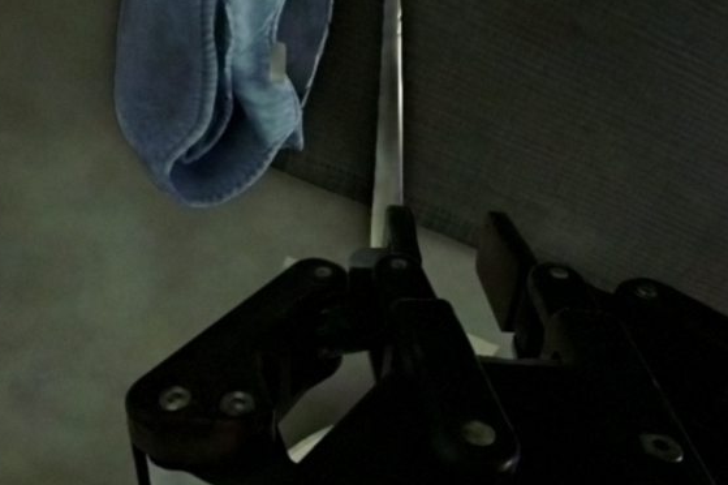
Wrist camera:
How much up or down, in tool terms, separates the jaws' aim from the point at [689, 237] in millimetres? Tell me briefly.
Just 36 mm down.
If you want to line up with the point at [689, 237], is it a left or a right move? Tell me briefly.
That's right.
Is the point at [505, 167] sitting left or right of the fingertips? Tell me briefly.
Right for the point at [505, 167].
Along the direction of approach, how far does the point at [505, 167] lie ahead of the tips in millimetres? Tell me briefly.
76 mm in the pointing direction.
